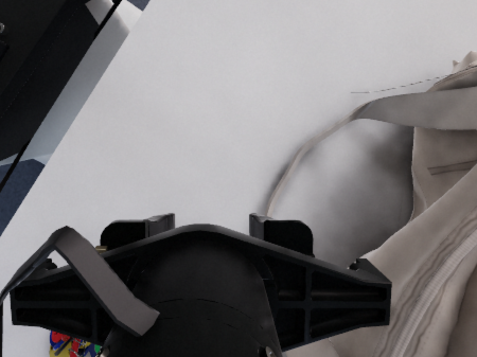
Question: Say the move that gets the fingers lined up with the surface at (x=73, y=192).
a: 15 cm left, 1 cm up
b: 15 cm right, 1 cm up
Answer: a

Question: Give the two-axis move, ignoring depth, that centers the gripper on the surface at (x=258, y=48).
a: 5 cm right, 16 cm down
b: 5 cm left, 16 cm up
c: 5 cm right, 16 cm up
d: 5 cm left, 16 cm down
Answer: c

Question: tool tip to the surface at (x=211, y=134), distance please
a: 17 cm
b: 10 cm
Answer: b

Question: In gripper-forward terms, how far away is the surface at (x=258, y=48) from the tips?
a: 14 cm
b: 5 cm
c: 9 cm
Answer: c

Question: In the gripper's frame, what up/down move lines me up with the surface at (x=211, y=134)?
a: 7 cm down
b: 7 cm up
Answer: b

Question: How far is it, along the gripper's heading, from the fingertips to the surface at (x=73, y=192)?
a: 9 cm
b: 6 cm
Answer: b

